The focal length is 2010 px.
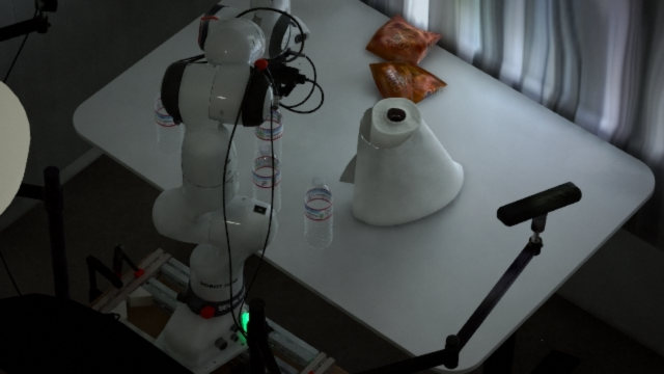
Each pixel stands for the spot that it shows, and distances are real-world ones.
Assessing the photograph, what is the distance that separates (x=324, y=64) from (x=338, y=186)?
16.14 inches

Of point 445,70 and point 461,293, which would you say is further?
point 445,70

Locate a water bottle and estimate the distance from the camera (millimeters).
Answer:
(319, 230), 4446 millimeters

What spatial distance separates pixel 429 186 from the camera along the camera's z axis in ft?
14.711

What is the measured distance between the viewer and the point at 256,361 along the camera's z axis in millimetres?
3888

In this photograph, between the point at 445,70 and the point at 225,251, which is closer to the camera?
the point at 225,251

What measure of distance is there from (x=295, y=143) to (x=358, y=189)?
11.57 inches

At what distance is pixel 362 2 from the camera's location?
5.073 m

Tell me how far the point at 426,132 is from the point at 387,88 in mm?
435

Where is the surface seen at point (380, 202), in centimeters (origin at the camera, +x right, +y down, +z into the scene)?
(10.7, 3.3, 448.0)

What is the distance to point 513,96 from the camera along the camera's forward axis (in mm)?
4843

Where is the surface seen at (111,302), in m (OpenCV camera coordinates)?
(-0.480, 0.252, 4.382)

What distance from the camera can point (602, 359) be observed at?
17.185ft

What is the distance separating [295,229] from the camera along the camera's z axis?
4.540m

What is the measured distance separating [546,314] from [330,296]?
110.5cm

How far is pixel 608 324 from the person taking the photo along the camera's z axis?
5.320 metres

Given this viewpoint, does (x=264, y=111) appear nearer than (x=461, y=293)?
Yes

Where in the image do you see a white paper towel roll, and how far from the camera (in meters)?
(409, 180), 4.428 meters

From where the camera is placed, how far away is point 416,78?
4833mm
